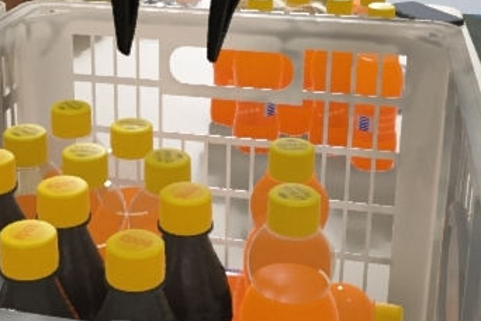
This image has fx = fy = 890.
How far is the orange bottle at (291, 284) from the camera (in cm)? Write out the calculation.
True size ≈ 4.3 cm
Opposite edges: (250, 279), (330, 290)
Size in the image = sqrt((330 - 250)^2 + (290 - 279)^2) = 81 px
Depth = focal length * true size / size in the image = 890 * 4.3 / 81 = 47.2 cm
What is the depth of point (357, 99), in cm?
62.0
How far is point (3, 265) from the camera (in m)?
0.420
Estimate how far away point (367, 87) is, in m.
0.916
